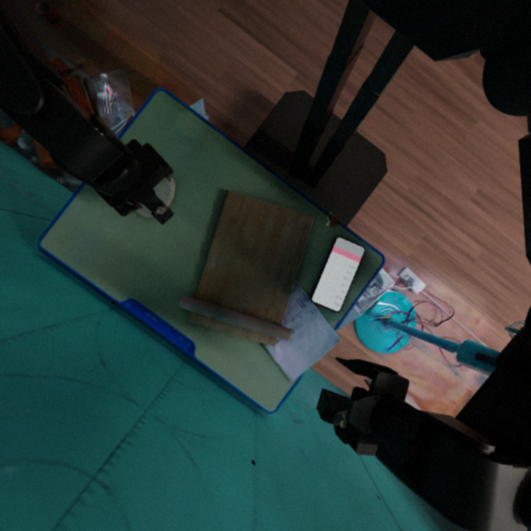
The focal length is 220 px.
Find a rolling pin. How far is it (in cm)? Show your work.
Pixel: (221, 314)
Endpoints: (179, 300), (291, 335)
Size in pixels = √((291 - 179)² + (335 - 300)²) = 117 px
True size ≈ 24.2 cm
Depth = focal length · true size / size in pixels = 220 · 24.2 / 117 = 45.5 cm
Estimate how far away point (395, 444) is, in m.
0.234
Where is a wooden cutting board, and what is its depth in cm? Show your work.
Pixel: (263, 290)
Endpoints: (211, 244), (297, 271)
Size in pixels = √((297 - 211)² + (271 - 244)²) = 90 px
True size ≈ 19.7 cm
Depth = focal length · true size / size in pixels = 220 · 19.7 / 90 = 48.2 cm
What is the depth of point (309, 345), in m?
0.503
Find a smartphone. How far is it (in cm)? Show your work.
Pixel: (333, 279)
Endpoints: (323, 307), (351, 241)
Size in pixels = √((351 - 323)² + (307 - 241)²) = 72 px
True size ≈ 16.2 cm
Depth = focal length · true size / size in pixels = 220 · 16.2 / 72 = 49.5 cm
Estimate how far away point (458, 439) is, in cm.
20.7
